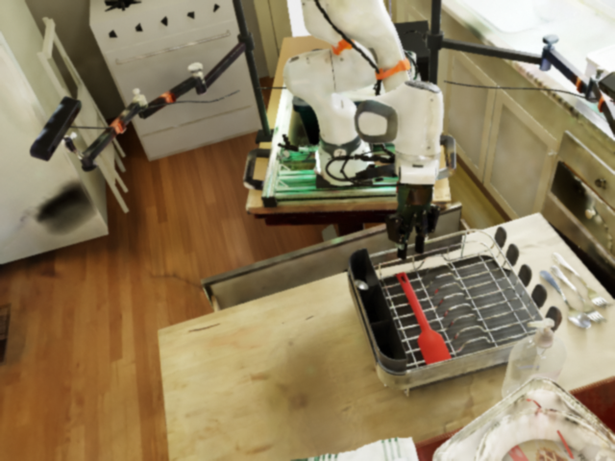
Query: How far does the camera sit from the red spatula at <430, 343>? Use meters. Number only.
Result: 1.18
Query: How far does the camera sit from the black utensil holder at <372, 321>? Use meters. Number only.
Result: 1.24
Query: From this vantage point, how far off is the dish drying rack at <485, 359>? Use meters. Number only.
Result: 1.10
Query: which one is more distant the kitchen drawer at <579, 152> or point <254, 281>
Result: kitchen drawer at <579, 152>
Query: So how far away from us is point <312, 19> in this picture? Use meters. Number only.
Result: 1.27
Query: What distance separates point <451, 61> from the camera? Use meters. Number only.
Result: 2.59
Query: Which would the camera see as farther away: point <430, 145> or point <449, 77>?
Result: point <449, 77>
